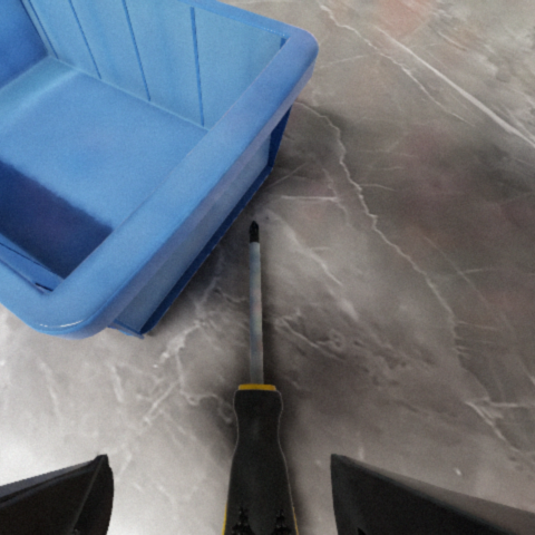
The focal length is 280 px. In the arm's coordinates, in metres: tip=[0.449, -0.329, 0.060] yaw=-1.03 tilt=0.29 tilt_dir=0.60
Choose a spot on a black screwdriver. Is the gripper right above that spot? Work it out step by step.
Black screwdriver: pixel (260, 457)
Spot straight below the gripper: (226, 454)
Error right in the picture: about 0.011 m
Error up in the picture: about 0.003 m
Picture right, in the arm's axes = (cos(yaw), sin(yaw)) = (cos(-1.03), sin(-1.03)) = (0.515, -0.857)
Picture up, in the arm's axes = (-sin(yaw), cos(yaw)) = (0.857, 0.515)
Move = error right * picture right + error up * picture up = 0.011 * (0.515, -0.857) + 0.003 * (0.857, 0.515) = (0.008, -0.008) m
Goal = tip + move = (0.449, -0.329) + (0.008, -0.008) = (0.457, -0.337) m
Length of the move = sqrt(0.008^2 + (-0.008)^2) = 0.011 m
Lined up (within 0.02 m)? 0.011 < 0.02, so yes
